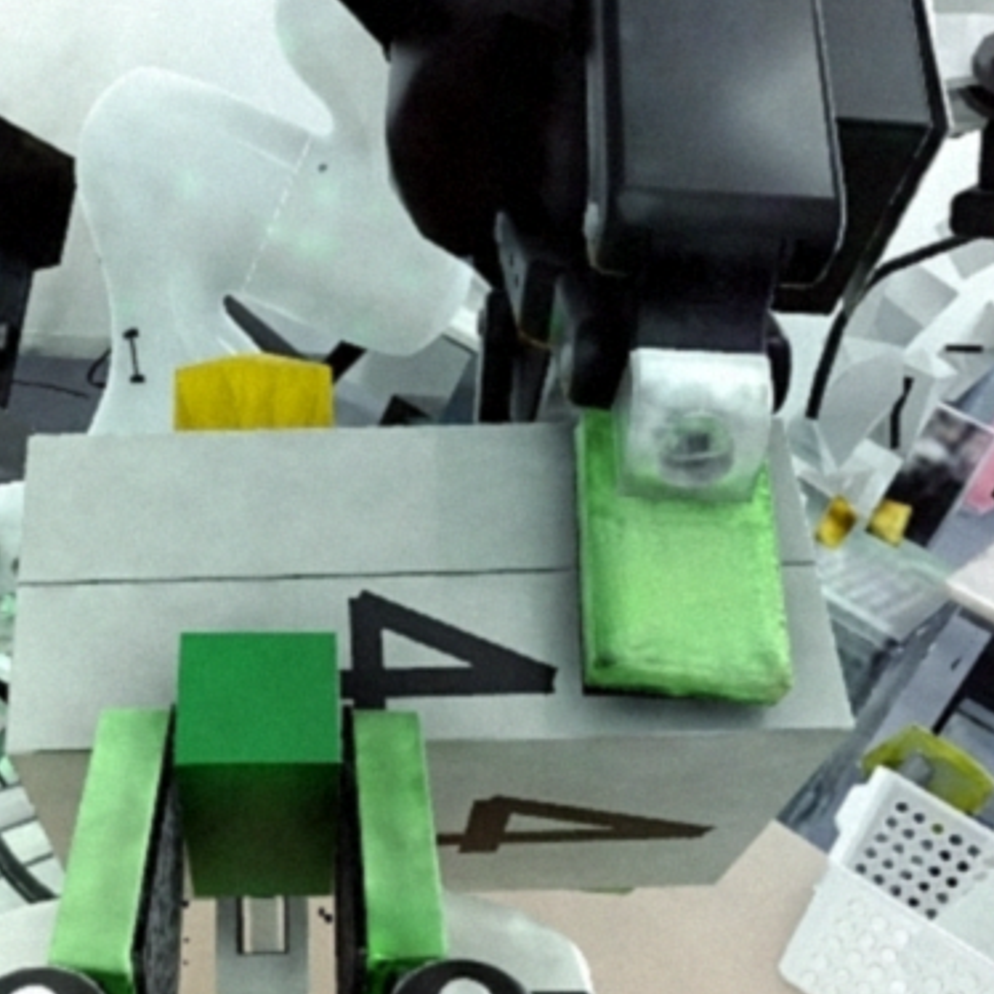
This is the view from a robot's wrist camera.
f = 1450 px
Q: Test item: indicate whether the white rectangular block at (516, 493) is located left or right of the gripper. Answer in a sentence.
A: In the photo, the white rectangular block at (516, 493) is found to the right of the gripper.
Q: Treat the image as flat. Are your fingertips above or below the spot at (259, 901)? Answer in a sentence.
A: The fingertips appear above the spot at (259, 901) in the image.
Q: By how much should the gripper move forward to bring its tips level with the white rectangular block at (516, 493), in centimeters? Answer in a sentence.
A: Along where the gripper points, the separation between its tips and the white rectangular block at (516, 493) is 4.3 cm.
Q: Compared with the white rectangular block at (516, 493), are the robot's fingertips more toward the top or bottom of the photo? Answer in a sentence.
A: The robot's fingertips are nearer the bottom of the photo than the white rectangular block at (516, 493).
